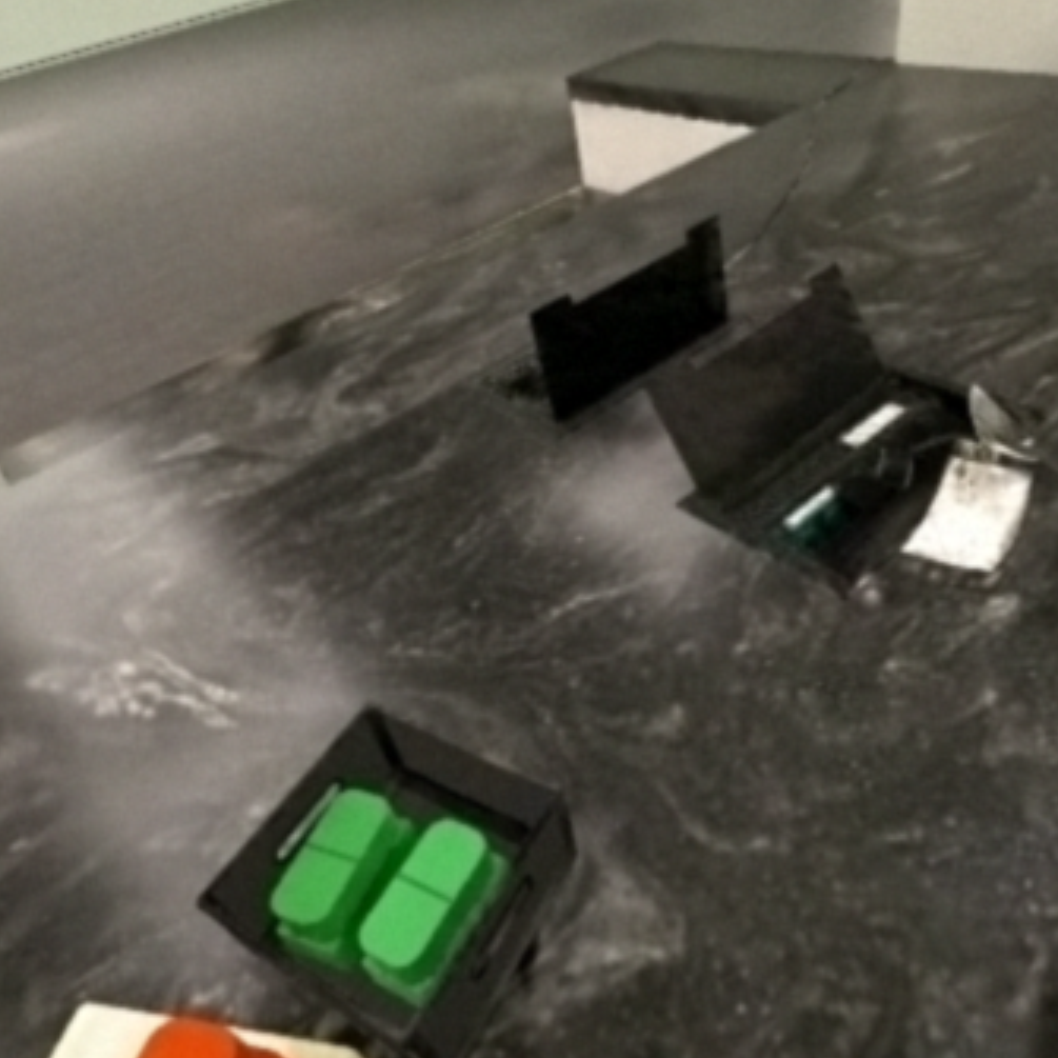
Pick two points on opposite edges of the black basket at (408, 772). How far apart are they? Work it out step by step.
True size ≈ 12.1 cm
Edges: (291, 791), (523, 952)
Size in the image = √((523 - 291)² + (952 - 791)²) = 282 px
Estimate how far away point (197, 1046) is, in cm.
23.4
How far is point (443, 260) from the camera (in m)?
1.402
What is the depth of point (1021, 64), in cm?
110.8
